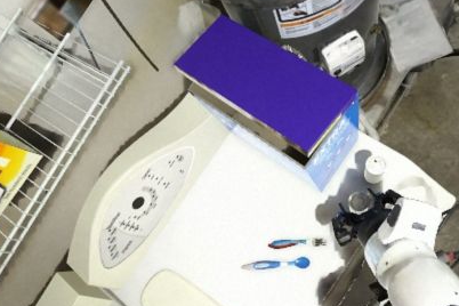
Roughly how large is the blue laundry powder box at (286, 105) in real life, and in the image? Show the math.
Physical size ≈ 37.3 cm
Edge pixels: (193, 43), (351, 149)
Size in pixels = √((351 − 193)² + (149 − 43)²) = 190 px
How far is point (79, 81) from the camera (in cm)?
88.2
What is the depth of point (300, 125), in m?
0.504
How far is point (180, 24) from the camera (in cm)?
108.0
